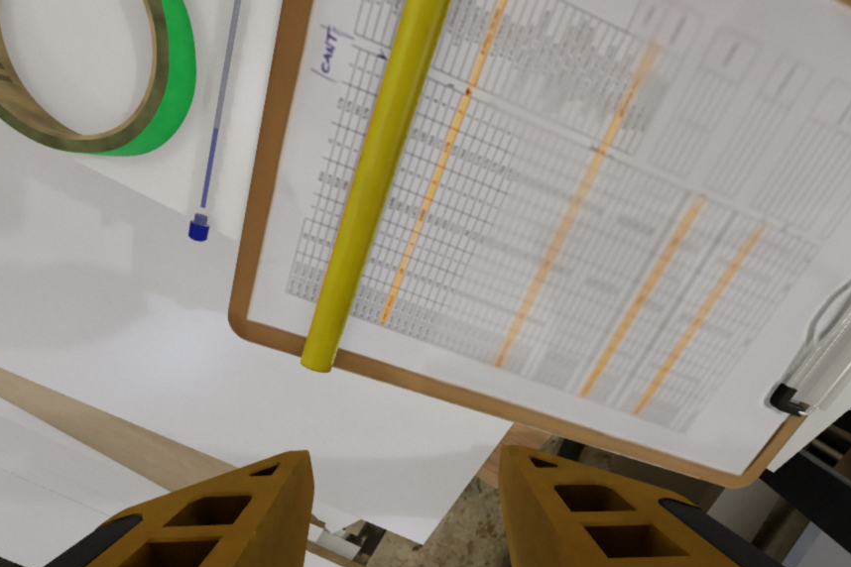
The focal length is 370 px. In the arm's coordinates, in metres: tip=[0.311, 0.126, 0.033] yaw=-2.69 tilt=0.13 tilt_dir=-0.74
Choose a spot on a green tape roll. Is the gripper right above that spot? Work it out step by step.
Green tape roll: at (16, 105)
Going straight down, the gripper lands at: (416, 323)
Error right in the image ≈ -0.167 m
Error up in the image ≈ 0.101 m
Image right, in the arm's axes = (cos(yaw), sin(yaw)) = (cos(-2.69), sin(-2.69)) = (-0.900, -0.436)
Image up, in the arm's axes = (-sin(yaw), cos(yaw)) = (0.436, -0.900)
Move = error right × image right + error up × image up = -0.167 × (-0.900, -0.436) + 0.101 × (0.436, -0.900) = (0.194, -0.018) m
Goal = tip + move = (0.311, 0.126) + (0.194, -0.018) = (0.505, 0.108) m
Distance to move = √(0.194² + (-0.018)²) = 0.195 m
Lined up (within 0.02 m)? 0.195 ≥ 0.02, so no
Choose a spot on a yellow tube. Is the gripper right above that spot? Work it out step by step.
Yellow tube: at (405, 86)
Going straight down, the gripper lands at: (416, 323)
Error right in the image ≈ -0.004 m
Error up in the image ≈ 0.108 m
Image right, in the arm's axes = (cos(yaw), sin(yaw)) = (cos(-2.69), sin(-2.69)) = (-0.900, -0.436)
Image up, in the arm's axes = (-sin(yaw), cos(yaw)) = (0.436, -0.900)
Move = error right × image right + error up × image up = -0.004 × (-0.900, -0.436) + 0.108 × (0.436, -0.900) = (0.051, -0.095) m
Goal = tip + move = (0.311, 0.126) + (0.051, -0.095) = (0.362, 0.031) m
Distance to move = √(0.051² + (-0.095)²) = 0.108 m
Lined up (within 0.02 m)? 0.108 ≥ 0.02, so no
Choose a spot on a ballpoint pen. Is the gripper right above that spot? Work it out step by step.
Ballpoint pen: at (230, 55)
Going straight down, the gripper lands at: (416, 323)
Error right in the image ≈ -0.077 m
Error up in the image ≈ 0.119 m
Image right, in the arm's axes = (cos(yaw), sin(yaw)) = (cos(-2.69), sin(-2.69)) = (-0.900, -0.436)
Image up, in the arm's axes = (-sin(yaw), cos(yaw)) = (0.436, -0.900)
Move = error right × image right + error up × image up = -0.077 × (-0.900, -0.436) + 0.119 × (0.436, -0.900) = (0.121, -0.074) m
Goal = tip + move = (0.311, 0.126) + (0.121, -0.074) = (0.432, 0.052) m
Distance to move = √(0.121² + (-0.074)²) = 0.142 m
Lined up (within 0.02 m)? 0.142 ≥ 0.02, so no
